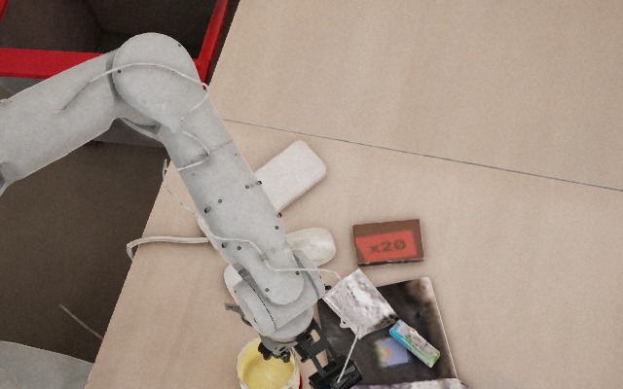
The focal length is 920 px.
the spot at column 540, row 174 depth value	162 cm.
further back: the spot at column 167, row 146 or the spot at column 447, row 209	The spot at column 447, row 209.
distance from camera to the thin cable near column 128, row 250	159 cm.
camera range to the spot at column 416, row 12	180 cm.
